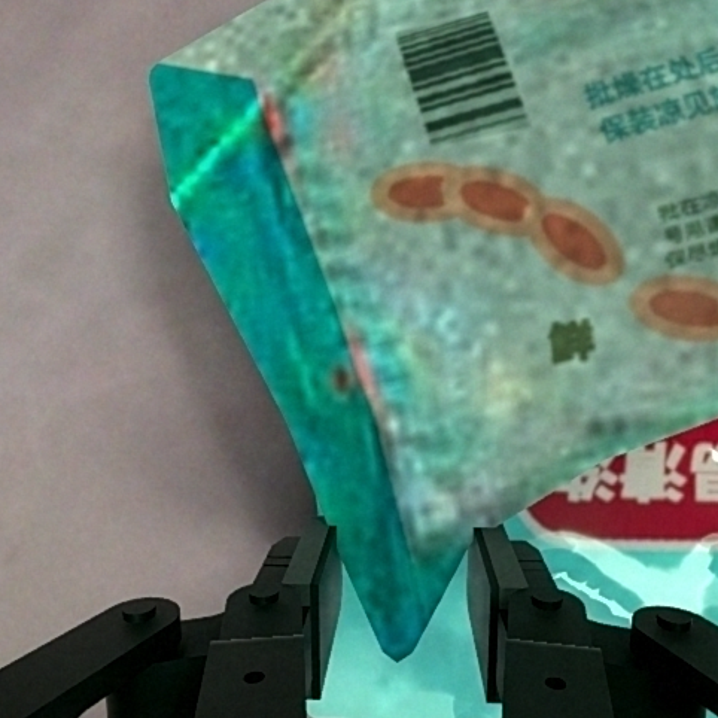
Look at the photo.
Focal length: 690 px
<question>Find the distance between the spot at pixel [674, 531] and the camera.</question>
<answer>0.162 m</answer>
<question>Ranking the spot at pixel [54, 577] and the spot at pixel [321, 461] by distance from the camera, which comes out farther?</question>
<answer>the spot at pixel [54, 577]</answer>
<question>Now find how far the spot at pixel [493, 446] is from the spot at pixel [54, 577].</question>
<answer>0.123 m</answer>
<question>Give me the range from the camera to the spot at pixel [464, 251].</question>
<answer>0.144 m</answer>
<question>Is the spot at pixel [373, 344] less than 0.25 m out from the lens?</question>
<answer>yes</answer>
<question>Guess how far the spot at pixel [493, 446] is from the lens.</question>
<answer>0.144 m</answer>
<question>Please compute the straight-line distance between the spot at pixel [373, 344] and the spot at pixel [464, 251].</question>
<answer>0.027 m</answer>
